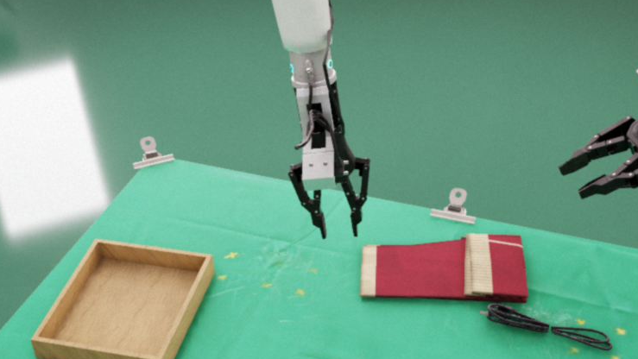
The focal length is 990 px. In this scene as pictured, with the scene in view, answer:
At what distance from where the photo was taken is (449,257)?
1595 millimetres

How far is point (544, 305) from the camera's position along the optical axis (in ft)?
4.968

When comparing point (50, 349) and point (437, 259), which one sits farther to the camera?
point (437, 259)

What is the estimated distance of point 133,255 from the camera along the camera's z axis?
160.4 centimetres

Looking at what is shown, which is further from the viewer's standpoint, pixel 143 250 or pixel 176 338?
pixel 143 250

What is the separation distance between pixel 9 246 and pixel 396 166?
3.789 ft

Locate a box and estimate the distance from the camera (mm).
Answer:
(116, 295), 1552 mm

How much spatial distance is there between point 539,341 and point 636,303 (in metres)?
0.178

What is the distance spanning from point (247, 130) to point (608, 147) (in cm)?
190.5

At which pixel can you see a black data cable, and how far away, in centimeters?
(494, 312), 147.2 centimeters

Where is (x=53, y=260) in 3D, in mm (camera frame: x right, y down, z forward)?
(-728, 222, 2692)

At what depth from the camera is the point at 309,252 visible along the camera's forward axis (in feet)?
5.345

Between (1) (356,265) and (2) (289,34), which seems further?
(1) (356,265)

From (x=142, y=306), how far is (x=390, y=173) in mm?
1533

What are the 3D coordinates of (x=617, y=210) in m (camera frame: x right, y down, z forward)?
(0.842, 0.087, 2.796)

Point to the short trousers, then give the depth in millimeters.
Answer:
(497, 257), 1578 millimeters

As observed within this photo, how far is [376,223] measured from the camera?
1686 mm

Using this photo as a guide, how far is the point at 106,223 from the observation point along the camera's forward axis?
1.708 meters

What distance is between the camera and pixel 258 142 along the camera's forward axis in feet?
10.239

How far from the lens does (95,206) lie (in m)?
2.880
